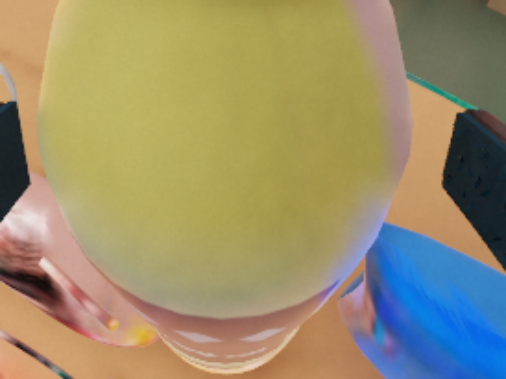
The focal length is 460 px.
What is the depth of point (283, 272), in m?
0.061
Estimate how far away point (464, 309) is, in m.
0.115
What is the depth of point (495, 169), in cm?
7.6
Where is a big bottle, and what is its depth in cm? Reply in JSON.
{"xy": [281, 172], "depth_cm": 5.1}
